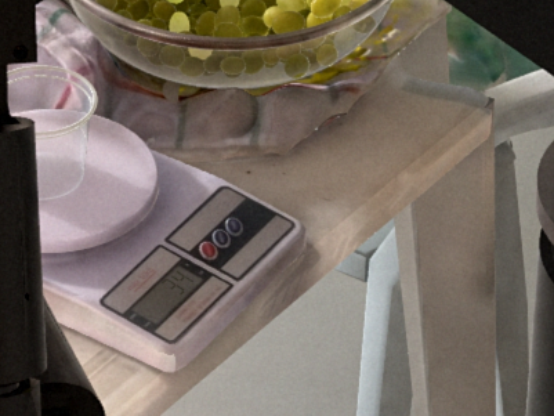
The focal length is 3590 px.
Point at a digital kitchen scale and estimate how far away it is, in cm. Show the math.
Position in the image: (131, 238)
Edges: (44, 199), (245, 306)
Size in the image = sqrt((245 - 44)**2 + (306 - 199)**2) = 228 px
True size ~ 15.1 cm
Depth = focal length * true size / size in the image = 3590 * 15.1 / 228 = 237.8 cm
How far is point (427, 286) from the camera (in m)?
2.655
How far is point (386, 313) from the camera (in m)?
2.854
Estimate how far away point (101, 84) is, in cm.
249.9
